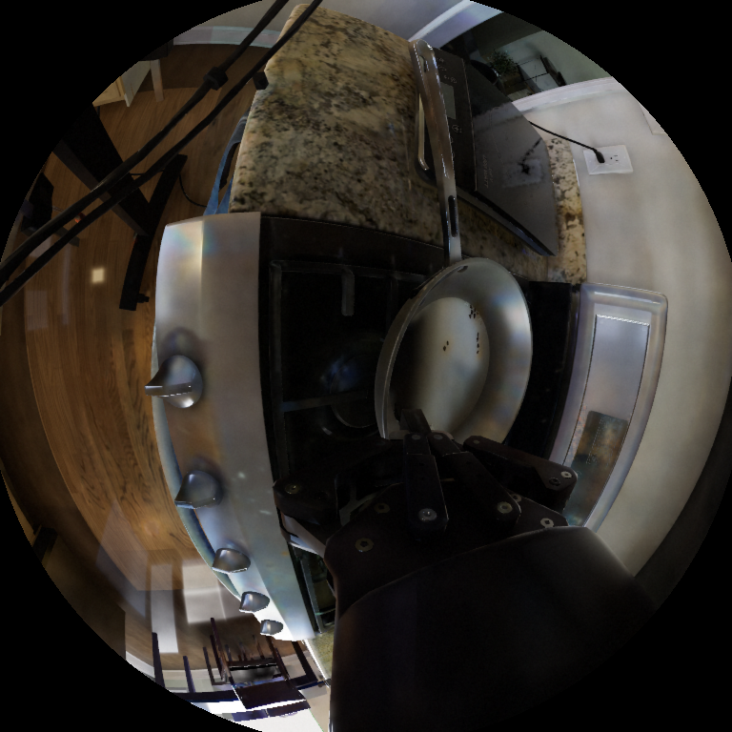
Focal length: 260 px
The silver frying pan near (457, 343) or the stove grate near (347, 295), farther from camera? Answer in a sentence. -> When the silver frying pan near (457, 343) and the stove grate near (347, 295) are compared by camera distance, the farther is the silver frying pan.
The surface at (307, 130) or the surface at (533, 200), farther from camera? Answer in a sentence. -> When the surface at (307, 130) and the surface at (533, 200) are compared by camera distance, the farther is the surface at (533, 200).
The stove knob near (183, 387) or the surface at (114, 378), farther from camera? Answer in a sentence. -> When the stove knob near (183, 387) and the surface at (114, 378) are compared by camera distance, the farther is the surface at (114, 378).
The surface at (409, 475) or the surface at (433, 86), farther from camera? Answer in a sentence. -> When the surface at (409, 475) and the surface at (433, 86) are compared by camera distance, the farther is the surface at (433, 86).
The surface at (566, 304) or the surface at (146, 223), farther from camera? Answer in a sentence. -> When the surface at (566, 304) and the surface at (146, 223) are compared by camera distance, the farther is the surface at (146, 223).
